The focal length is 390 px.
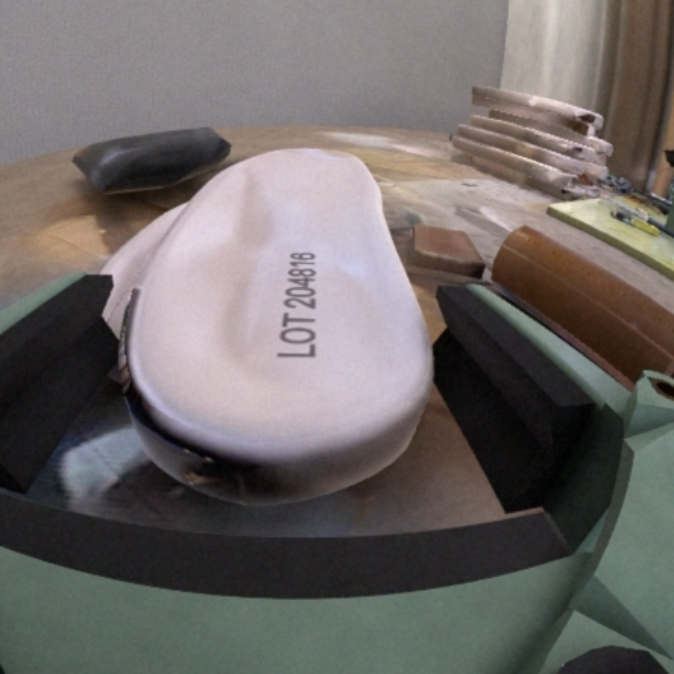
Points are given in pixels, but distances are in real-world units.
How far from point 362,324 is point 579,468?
0.059 metres

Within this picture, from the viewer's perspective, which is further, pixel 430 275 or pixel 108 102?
pixel 108 102

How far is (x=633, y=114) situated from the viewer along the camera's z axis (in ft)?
3.023

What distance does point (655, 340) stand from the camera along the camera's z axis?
0.407 feet

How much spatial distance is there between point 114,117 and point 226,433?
2.865ft

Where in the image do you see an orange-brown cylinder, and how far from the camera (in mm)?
(656, 337), 124 mm

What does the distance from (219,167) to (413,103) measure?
986 millimetres

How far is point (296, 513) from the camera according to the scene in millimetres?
94

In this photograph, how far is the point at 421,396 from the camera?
72 mm

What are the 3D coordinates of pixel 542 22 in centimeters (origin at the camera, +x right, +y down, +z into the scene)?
(86.0, -121.2, 100.8)

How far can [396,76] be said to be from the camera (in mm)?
999

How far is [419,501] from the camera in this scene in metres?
0.101

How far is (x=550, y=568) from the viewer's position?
0.022 meters

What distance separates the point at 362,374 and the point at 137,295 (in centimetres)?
6.2

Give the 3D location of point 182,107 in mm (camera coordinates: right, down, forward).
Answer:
(-338, -521, 710)

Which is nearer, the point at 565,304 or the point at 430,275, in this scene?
the point at 565,304

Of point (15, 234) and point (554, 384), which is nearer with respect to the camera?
point (554, 384)

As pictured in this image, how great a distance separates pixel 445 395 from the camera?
0.082m
